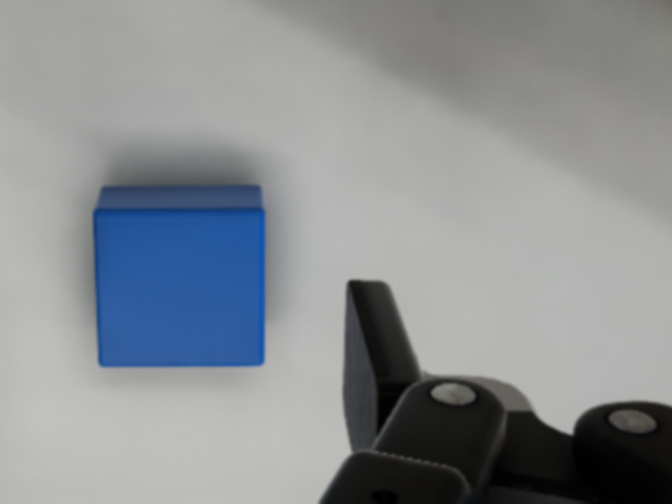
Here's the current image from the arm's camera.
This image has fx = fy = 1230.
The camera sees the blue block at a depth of 0.207 m.
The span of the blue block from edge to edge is 0.029 m.
